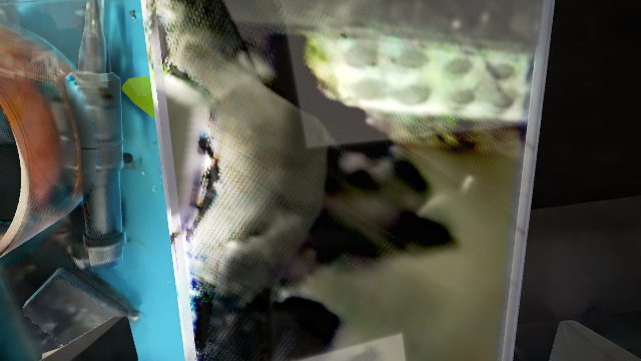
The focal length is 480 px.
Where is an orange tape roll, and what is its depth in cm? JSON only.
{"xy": [28, 107], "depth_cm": 14.8}
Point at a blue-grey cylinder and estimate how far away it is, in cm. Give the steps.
Pixel: (102, 176)
Edges: (86, 11), (116, 265)
Size in the image = √((116 - 86)² + (265 - 11)²) = 256 px
True size ≈ 9.6 cm
Distance = focal length × true size / size in the image = 480 × 9.6 / 256 = 18.0 cm
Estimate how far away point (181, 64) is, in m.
0.087
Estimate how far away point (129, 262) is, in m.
0.206
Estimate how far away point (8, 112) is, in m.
0.142
